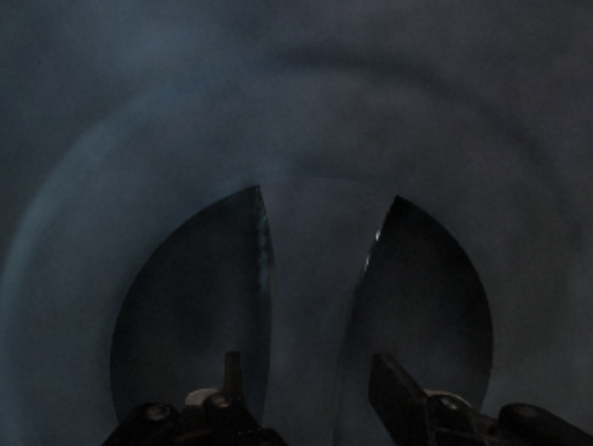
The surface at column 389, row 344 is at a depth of seven inches.
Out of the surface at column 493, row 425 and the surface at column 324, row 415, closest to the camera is the surface at column 493, row 425.
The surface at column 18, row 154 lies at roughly five inches from the camera.
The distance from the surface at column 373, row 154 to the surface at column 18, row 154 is four inches.
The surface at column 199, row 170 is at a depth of five inches.
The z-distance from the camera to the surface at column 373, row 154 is six inches.
